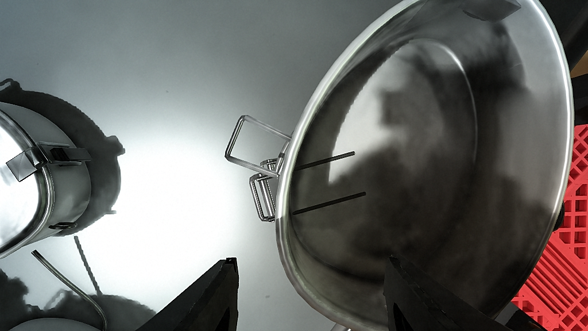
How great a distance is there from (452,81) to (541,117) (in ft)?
0.187

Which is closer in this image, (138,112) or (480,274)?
(480,274)

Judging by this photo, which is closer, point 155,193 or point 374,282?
point 374,282

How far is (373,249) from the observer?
192mm

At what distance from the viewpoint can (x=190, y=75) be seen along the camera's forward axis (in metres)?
0.325

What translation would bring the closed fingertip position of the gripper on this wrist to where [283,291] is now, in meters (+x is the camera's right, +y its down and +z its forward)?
(-0.017, 0.104, 0.240)

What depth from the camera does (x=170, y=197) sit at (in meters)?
0.329

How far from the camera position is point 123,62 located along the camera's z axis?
12.69 inches

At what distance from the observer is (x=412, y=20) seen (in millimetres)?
154

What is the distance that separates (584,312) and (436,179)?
129.6 centimetres

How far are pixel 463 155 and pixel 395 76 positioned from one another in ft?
0.214

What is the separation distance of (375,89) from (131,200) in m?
0.277

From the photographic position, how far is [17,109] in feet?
0.963

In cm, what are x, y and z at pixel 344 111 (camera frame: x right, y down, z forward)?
(3.1, -3.3, 18.9)

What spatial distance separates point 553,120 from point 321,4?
0.840ft

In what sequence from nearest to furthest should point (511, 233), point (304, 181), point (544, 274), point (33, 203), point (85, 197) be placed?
point (511, 233), point (304, 181), point (33, 203), point (85, 197), point (544, 274)

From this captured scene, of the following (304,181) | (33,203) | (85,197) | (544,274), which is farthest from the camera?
(544,274)

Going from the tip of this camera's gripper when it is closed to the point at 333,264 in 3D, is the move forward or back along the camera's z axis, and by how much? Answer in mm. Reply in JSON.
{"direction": "forward", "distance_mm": 96}

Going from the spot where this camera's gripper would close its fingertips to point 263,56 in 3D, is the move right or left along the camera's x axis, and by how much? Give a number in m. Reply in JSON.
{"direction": "left", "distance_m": 0.038}

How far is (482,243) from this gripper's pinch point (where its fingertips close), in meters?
0.118

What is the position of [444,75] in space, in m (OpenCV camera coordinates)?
(0.094, -0.056, 0.190)

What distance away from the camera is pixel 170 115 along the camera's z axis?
32.6 centimetres

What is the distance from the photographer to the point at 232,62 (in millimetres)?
325

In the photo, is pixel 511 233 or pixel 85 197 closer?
pixel 511 233

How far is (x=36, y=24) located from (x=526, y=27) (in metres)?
0.423

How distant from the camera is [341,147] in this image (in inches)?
7.47

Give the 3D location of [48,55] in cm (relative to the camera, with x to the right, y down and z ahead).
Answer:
(-25.7, -11.5, 32.0)
